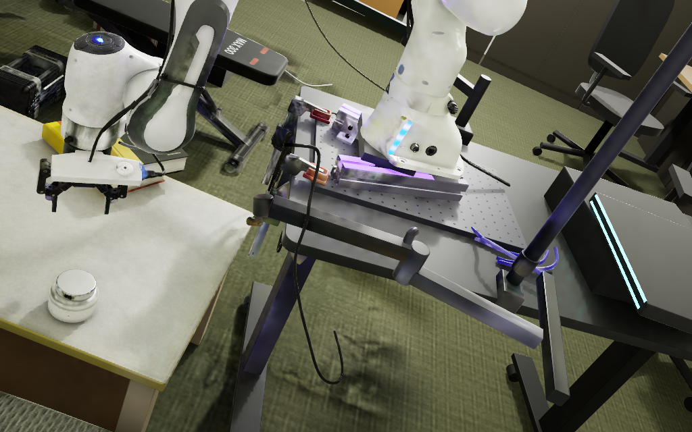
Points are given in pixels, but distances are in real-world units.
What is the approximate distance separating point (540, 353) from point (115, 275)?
1625 millimetres

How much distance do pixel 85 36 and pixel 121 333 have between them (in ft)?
1.66

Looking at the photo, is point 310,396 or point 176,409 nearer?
point 176,409

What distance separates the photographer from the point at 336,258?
1000 millimetres

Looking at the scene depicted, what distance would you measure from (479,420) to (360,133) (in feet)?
3.56

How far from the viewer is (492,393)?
196.8 cm

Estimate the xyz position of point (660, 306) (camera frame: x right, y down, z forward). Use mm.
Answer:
(521, 151, 1001)

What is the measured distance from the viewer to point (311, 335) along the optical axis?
1865mm

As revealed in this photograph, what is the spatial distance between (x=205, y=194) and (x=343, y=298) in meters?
0.75

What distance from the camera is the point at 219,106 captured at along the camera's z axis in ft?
9.04

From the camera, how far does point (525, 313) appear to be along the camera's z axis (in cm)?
108.4

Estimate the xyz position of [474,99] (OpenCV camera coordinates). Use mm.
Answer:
(315, -285, 1477)

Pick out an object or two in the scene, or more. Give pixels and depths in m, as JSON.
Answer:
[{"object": "silver cylinder", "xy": [67, 280], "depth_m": 1.033}, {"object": "dark grey box", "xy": [646, 253], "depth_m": 1.137}]

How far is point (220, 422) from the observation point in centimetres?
151.5

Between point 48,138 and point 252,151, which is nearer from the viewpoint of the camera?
point 48,138

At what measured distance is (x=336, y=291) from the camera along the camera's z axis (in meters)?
2.07

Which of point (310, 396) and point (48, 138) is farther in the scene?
point (310, 396)

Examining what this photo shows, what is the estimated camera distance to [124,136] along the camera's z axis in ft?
4.52
